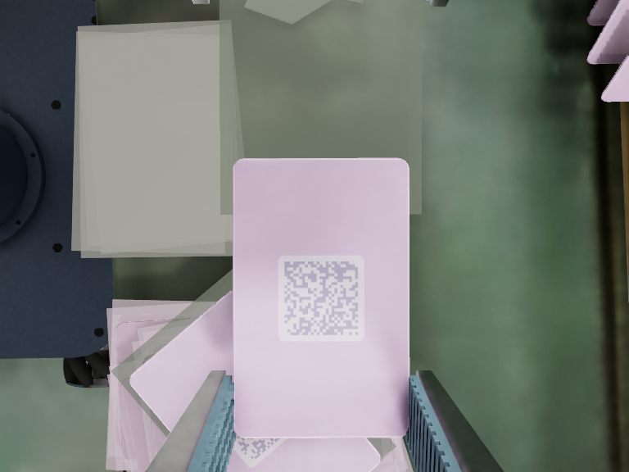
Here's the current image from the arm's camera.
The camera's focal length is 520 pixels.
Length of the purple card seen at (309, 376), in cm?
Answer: 8.5
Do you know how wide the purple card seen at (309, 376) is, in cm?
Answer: 5.4
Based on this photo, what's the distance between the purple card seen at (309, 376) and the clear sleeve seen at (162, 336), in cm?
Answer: 6.6
